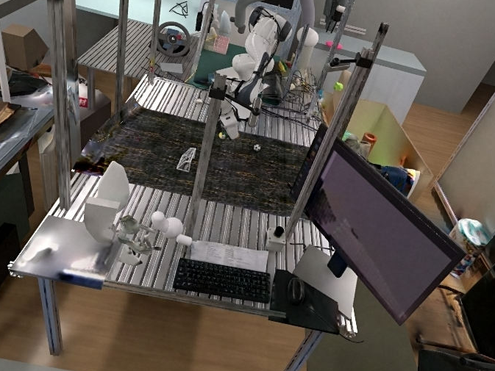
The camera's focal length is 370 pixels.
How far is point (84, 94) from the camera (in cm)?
283.2
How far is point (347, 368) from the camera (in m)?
1.95
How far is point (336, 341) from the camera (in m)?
2.05
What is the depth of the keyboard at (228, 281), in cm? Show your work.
Real span ≈ 34.3 cm
Edges: (175, 272), (269, 288)
Apparent span = √((269 − 175)² + (288 − 272)²) = 95 px
Depth = focal length × real span / apparent span = 370 × 34.3 / 95 = 133.6 cm
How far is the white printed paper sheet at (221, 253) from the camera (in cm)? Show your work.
Real span ≈ 29.7 cm
Edges: (191, 249), (266, 261)
Apparent span = √((266 − 191)² + (261 − 249)²) = 76 px
Depth = focal length × real span / apparent span = 370 × 29.7 / 76 = 144.6 cm
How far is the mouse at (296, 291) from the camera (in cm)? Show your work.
Real span ≈ 9.8 cm
Edges: (296, 277), (296, 305)
Apparent span = 305 − 277 = 28 px
Depth = focal length × real span / apparent span = 370 × 9.8 / 28 = 129.5 cm
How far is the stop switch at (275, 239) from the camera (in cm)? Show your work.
Real span ≈ 8.7 cm
Edges: (264, 239), (285, 239)
Apparent span = 285 − 264 = 21 px
Depth = focal length × real span / apparent span = 370 × 8.7 / 21 = 153.3 cm
